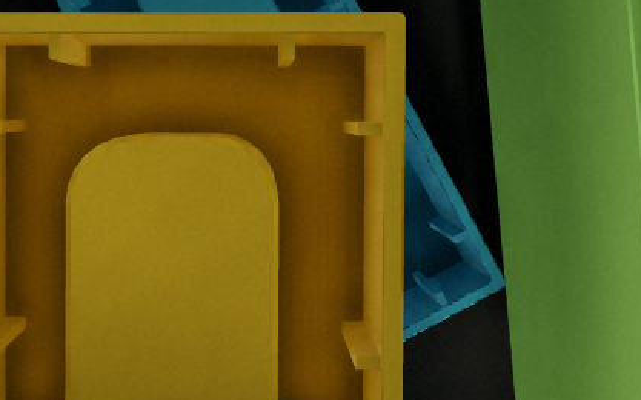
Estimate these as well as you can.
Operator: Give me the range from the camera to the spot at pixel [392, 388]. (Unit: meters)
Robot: 0.103 meters
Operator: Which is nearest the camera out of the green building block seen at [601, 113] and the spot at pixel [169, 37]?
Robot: the spot at pixel [169, 37]
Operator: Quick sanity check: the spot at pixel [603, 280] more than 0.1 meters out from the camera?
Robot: yes
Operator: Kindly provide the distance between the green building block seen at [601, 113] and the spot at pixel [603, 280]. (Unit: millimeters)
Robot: 19 millimeters
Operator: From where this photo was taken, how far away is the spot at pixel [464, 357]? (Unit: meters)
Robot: 0.214 meters
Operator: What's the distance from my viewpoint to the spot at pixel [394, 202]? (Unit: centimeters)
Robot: 10.3 centimeters
